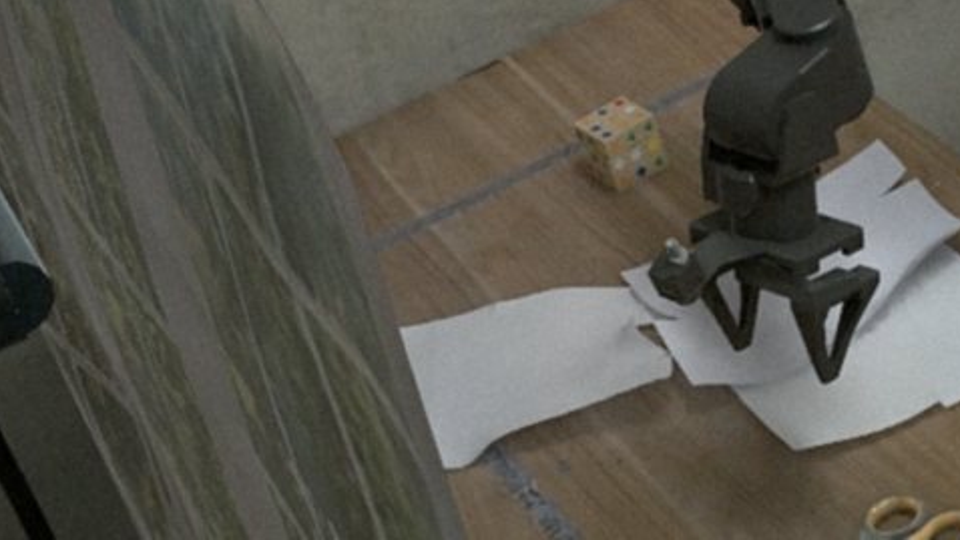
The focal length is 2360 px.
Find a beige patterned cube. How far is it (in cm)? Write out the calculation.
Position in the image: (623, 133)
Edge pixels: (602, 108), (641, 180)
Size in pixels = √((641 − 602)² + (180 − 108)²) = 82 px
Real size ≈ 7.5 cm
Distance from the camera = focal length × real size ÷ size in pixels = 2360 × 7.5 ÷ 82 = 215.9 cm
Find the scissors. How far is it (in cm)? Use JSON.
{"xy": [918, 508], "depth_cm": 160.9}
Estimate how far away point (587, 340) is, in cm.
191.2
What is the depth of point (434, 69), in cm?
235.9
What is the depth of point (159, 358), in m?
1.186
